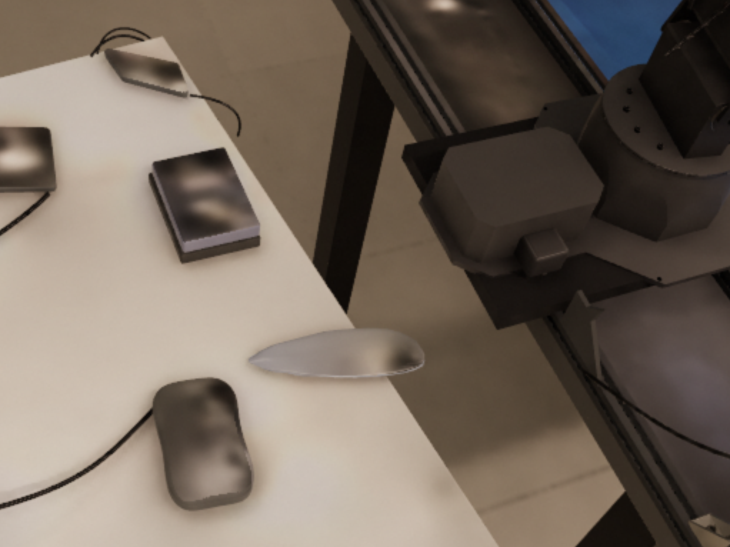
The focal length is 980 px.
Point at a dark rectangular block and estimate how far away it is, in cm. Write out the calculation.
Pixel: (217, 193)
Endpoints: (164, 220), (244, 189)
Size in pixels = √((244 - 164)² + (220 - 189)²) = 86 px
Real size ≈ 7.0 cm
Depth = focal length × real size / size in pixels = 980 × 7.0 / 86 = 79.8 cm
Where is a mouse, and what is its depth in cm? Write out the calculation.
Pixel: (183, 413)
Endpoints: (161, 451), (242, 435)
Size in pixels = √((242 - 161)² + (451 - 435)²) = 83 px
Real size ≈ 5.7 cm
Depth = focal length × real size / size in pixels = 980 × 5.7 / 83 = 67.3 cm
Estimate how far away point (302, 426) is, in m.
0.728
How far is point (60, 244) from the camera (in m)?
0.789
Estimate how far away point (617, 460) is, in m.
0.740
